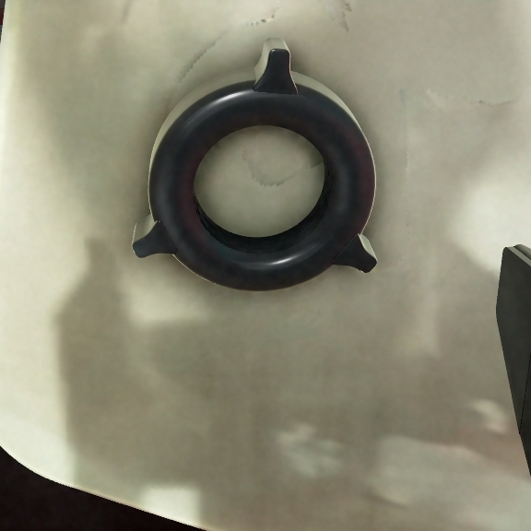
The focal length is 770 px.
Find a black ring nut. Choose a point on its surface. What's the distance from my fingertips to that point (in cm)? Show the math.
Where the fingertips would meet: pixel (224, 326), depth: about 12.4 cm
Black ring nut: pixel (349, 174), depth: about 17.9 cm
Ahead = object depth - fingertip depth = 17.9 - 12.4 = 5.5 cm
Right of the fingertips: about 3.1 cm
Down from the fingertips: about -3.1 cm
Distance = sqrt(ahead^2 + right^2 + down^2) = sqrt(5.5^2 + 3.1^2 + (-3.1)^2) = 7.0 cm
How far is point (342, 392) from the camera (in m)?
0.225
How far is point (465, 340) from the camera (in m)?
0.217
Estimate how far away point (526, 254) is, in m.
0.113
